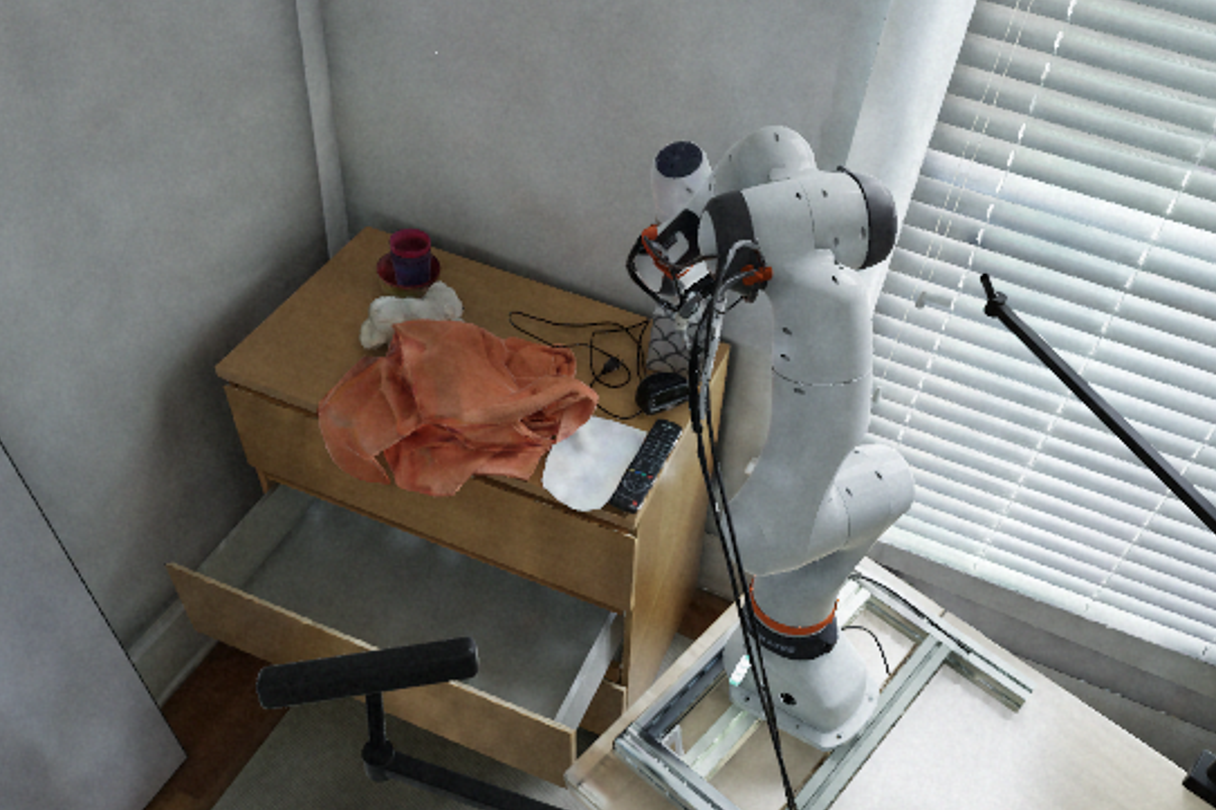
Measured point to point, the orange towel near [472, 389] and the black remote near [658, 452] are 32cm apart.
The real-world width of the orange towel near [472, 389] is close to 40cm.
